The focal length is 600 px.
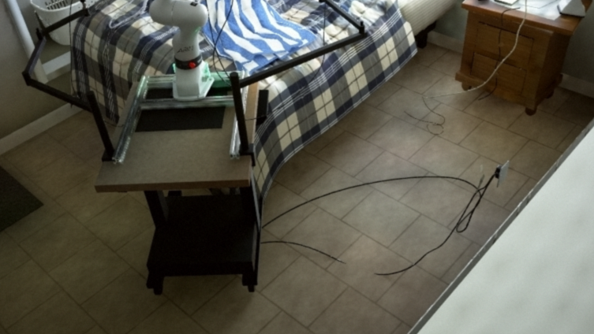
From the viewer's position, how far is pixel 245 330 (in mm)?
2626

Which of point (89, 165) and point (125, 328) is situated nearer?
point (125, 328)

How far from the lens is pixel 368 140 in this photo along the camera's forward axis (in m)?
3.55

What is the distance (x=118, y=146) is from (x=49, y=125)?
1.71m

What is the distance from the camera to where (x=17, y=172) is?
3.53m

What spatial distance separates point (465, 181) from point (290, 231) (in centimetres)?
99.5

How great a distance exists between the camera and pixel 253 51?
2983 mm

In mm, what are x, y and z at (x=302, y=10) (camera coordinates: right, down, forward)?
(31, -884, 3366)

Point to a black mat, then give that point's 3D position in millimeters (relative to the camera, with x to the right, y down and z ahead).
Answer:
(155, 123), at (-604, -186, 2535)

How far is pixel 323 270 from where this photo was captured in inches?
112.09

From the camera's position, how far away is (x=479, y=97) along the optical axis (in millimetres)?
3805

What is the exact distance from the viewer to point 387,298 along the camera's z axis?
2.71 meters

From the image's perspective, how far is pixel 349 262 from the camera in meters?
2.87

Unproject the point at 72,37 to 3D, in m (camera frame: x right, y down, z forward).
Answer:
(-1.334, -0.770, 3.533)

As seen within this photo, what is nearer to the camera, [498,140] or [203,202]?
[203,202]

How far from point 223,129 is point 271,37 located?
0.81 metres

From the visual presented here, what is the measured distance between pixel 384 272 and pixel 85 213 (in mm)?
1636

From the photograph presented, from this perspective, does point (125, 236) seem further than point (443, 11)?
No
